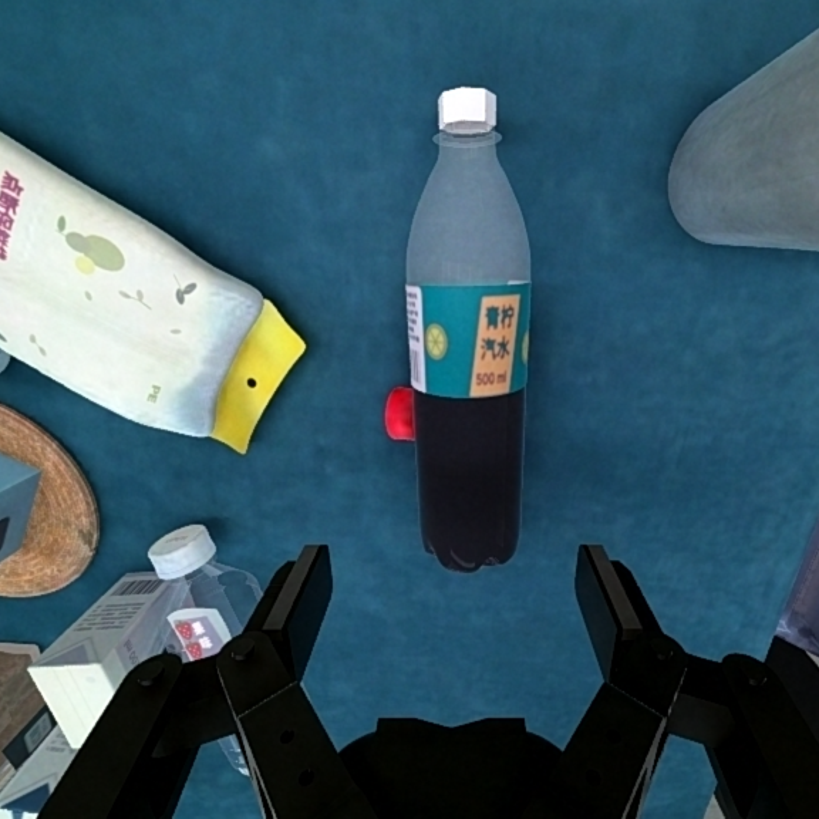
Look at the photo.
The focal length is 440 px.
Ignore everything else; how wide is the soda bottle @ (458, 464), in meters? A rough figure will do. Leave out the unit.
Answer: 0.06
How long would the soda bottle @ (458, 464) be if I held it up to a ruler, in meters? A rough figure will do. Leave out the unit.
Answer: 0.23
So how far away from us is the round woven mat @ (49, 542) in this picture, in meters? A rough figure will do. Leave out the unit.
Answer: 0.30
